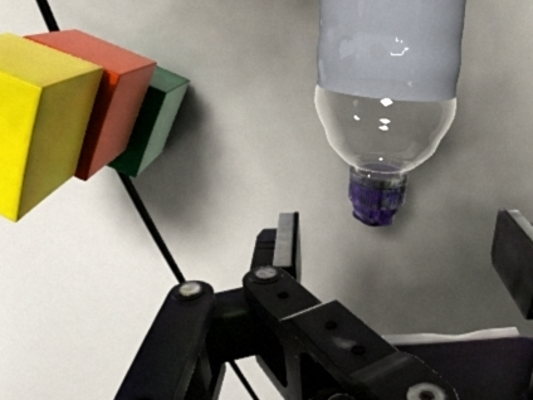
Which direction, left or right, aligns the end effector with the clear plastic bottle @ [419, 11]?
right
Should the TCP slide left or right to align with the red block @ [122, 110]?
left
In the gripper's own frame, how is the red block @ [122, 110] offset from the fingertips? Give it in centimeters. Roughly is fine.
left by 11; up by 4; forward by 5
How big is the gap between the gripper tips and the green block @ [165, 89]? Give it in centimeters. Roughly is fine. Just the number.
14
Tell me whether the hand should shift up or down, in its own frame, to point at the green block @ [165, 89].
up
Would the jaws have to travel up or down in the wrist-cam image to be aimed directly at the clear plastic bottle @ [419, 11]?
up
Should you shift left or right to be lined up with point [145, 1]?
left
